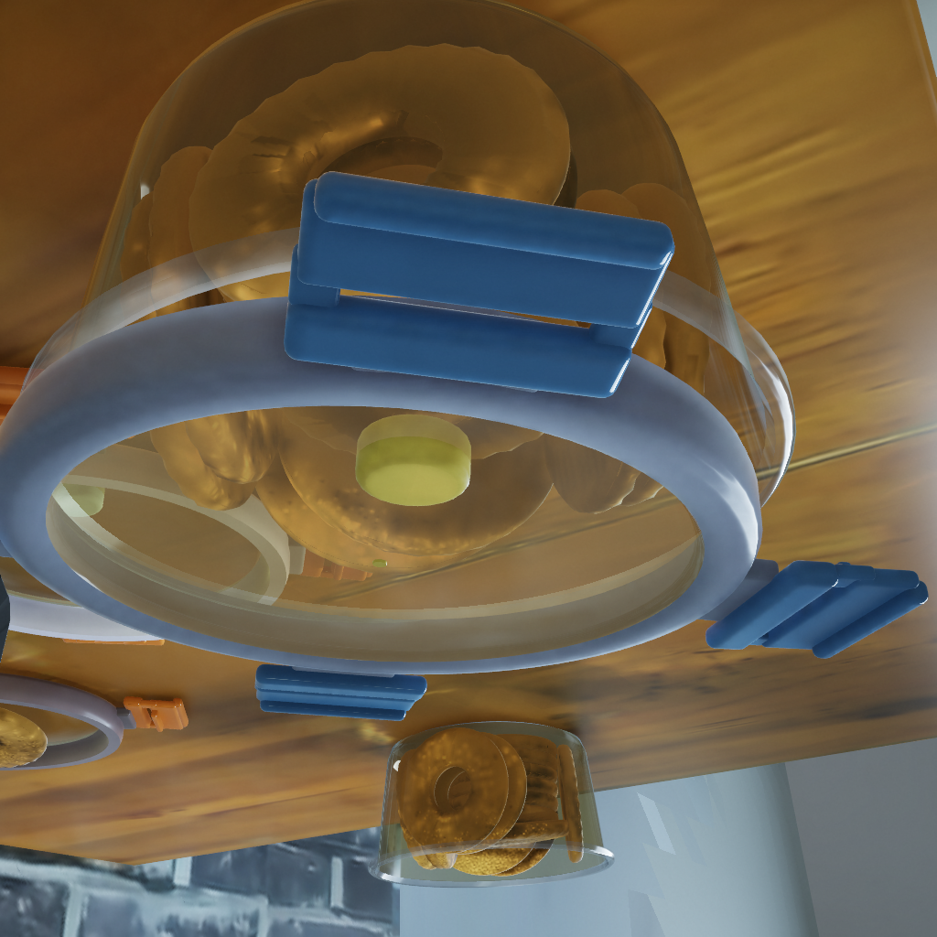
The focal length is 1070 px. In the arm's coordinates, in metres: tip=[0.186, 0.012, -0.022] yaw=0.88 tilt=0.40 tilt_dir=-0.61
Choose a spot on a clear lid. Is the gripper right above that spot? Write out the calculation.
Clear lid: pixel (305, 457)
Going straight down, the gripper lands at: (496, 290)
Error right in the picture ~ -0.024 m
Error up in the picture ~ -0.040 m
Picture right, in the arm's axes = (cos(yaw), sin(yaw)) = (cos(0.88), sin(0.88)) = (0.637, 0.771)
Picture up, in the arm's axes = (-sin(yaw), cos(yaw)) = (-0.771, 0.637)
Move = error right * picture right + error up * picture up = -0.024 * (0.637, 0.771) + (-0.040) * (-0.771, 0.637) = (0.016, -0.044) m
Target = tip + move = (0.186, 0.012) + (0.016, -0.044) = (0.202, -0.032) m
Distance to move = sqrt(0.016**2 + (-0.044)**2) = 0.047 m
Lined up (within 0.02 m)? 0.047 >= 0.02, so no
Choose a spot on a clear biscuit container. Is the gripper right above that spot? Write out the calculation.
Clear biscuit container: pixel (426, 775)
Going straight down, the gripper lands at: (496, 290)
Error right in the picture ~ -0.019 m
Error up in the picture ~ -0.417 m
Picture right, in the arm's axes = (cos(yaw), sin(yaw)) = (cos(0.88), sin(0.88)) = (0.637, 0.771)
Picture up, in the arm's axes = (-sin(yaw), cos(yaw)) = (-0.771, 0.637)
Move = error right * picture right + error up * picture up = -0.019 * (0.637, 0.771) + (-0.417) * (-0.771, 0.637) = (0.309, -0.280) m
Target = tip + move = (0.186, 0.012) + (0.309, -0.280) = (0.495, -0.268) m
Distance to move = sqrt(0.309**2 + (-0.280)**2) = 0.417 m
Lined up (within 0.02 m)? 0.417 >= 0.02, so no
